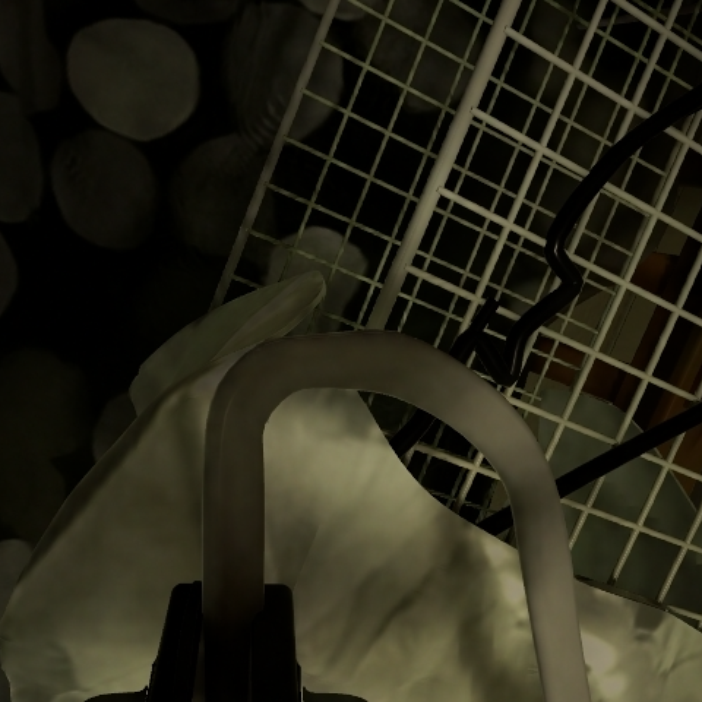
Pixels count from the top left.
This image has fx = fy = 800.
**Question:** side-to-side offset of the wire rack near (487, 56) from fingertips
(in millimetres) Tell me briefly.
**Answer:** 76 mm right, approximately.

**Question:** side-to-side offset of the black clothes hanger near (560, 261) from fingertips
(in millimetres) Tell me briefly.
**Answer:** 106 mm right, approximately.

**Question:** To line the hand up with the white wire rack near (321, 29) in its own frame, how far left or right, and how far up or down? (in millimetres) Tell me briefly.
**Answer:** You'd move 36 mm right and 143 mm up.

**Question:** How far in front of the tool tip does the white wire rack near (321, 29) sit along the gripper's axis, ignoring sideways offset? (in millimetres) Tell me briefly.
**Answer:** About 331 mm, forward only.

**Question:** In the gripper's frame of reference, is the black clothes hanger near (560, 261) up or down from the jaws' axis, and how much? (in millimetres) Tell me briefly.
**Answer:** Offset is 47 mm up.

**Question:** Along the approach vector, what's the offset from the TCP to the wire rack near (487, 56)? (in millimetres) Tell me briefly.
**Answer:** 140 mm ahead.

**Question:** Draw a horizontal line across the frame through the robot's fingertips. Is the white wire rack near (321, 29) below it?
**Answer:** No.

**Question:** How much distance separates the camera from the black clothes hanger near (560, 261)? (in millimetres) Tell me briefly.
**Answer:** Approximately 270 mm.

